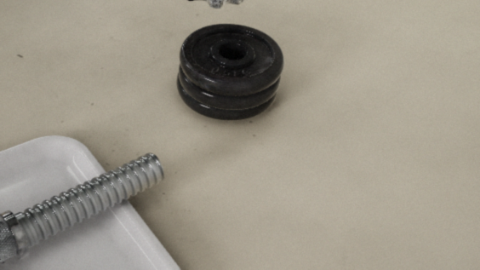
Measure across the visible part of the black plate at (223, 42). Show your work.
Physical span ≈ 9.2 cm
Edges: (179, 60), (284, 60)
Span in the image = 284 - 179 = 105 px
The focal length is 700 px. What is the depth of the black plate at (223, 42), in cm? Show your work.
Depth = focal length × physical span / span in the image = 700 × 9.2 / 105 = 61.3 cm
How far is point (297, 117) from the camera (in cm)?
63.8
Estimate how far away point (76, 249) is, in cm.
49.3
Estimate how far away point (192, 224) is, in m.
0.53
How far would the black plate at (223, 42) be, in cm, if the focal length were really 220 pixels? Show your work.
Depth = focal length × physical span / span in the image = 220 × 9.2 / 105 = 19.3 cm
